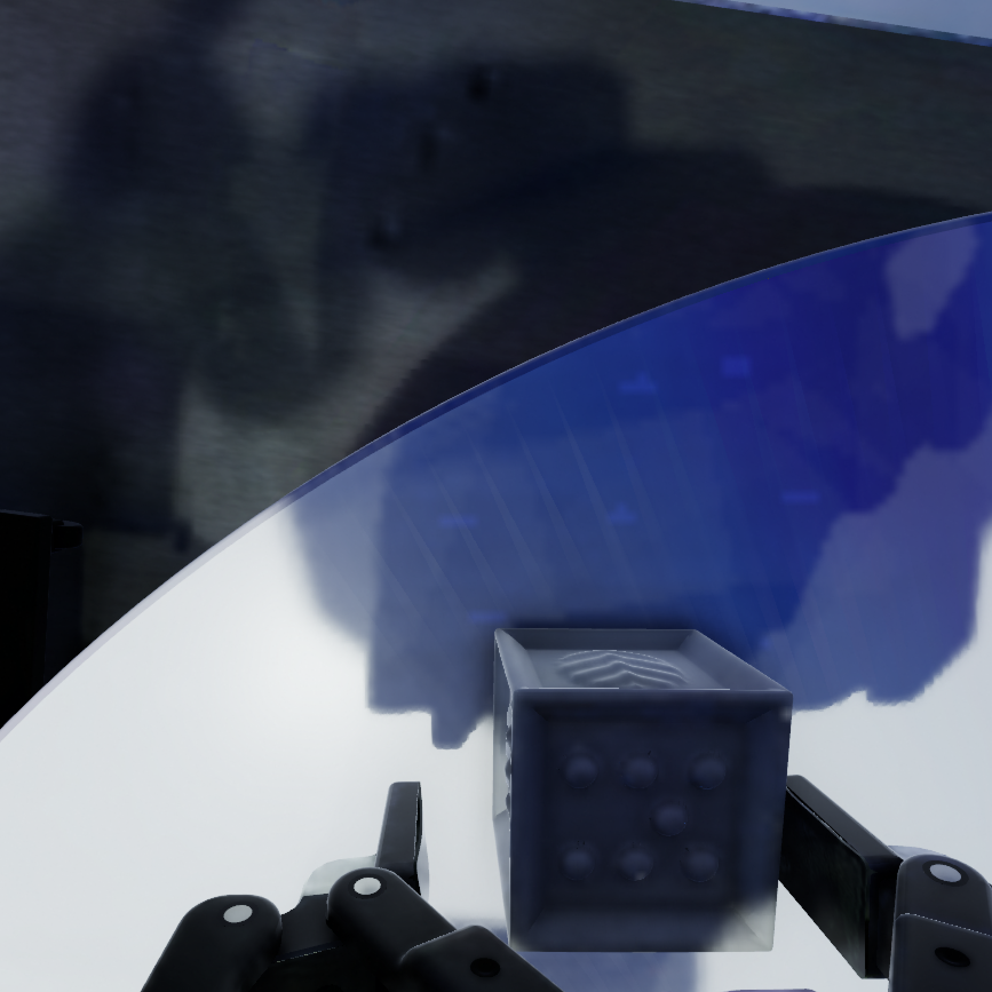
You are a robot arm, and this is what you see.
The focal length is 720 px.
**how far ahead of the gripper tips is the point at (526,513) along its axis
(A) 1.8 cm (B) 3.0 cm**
(B)

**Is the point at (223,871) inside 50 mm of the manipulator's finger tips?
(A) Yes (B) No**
(B)

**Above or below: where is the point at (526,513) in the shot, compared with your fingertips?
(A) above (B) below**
(A)

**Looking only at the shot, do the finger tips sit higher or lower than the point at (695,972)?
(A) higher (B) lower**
(A)

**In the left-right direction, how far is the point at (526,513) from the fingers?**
1.1 cm to the left.

